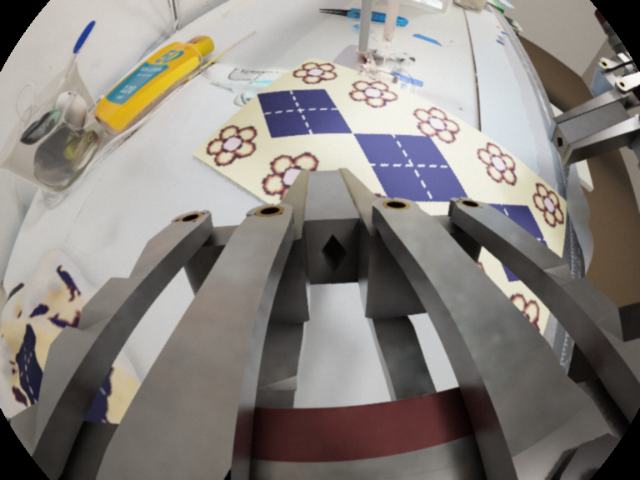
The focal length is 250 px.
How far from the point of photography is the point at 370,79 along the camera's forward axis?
0.159 meters

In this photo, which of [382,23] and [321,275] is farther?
[382,23]

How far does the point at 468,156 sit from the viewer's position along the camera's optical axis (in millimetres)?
132

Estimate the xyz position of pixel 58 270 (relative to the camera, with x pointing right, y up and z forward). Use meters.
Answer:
(-0.179, -0.021, 0.102)

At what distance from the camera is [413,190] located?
0.125 metres

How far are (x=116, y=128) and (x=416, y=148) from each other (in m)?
0.234

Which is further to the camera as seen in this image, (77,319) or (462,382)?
(77,319)

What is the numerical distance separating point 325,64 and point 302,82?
33 millimetres

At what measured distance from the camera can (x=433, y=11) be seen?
0.241 m

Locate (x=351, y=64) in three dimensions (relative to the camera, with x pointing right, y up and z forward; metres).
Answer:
(0.026, 0.146, 0.171)

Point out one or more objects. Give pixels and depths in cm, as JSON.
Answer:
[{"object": "yellow sunscreen bottle", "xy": [112, 108], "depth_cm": 14.4}, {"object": "clear plastic tub", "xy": [77, 133], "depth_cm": 12.4}]

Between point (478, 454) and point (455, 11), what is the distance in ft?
1.732

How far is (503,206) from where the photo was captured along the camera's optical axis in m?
0.121

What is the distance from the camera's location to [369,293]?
5.4 centimetres

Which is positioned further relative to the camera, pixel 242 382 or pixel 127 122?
pixel 127 122

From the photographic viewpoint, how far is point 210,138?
0.472 feet

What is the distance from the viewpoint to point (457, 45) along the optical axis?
19.5 centimetres

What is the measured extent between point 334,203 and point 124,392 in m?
0.137
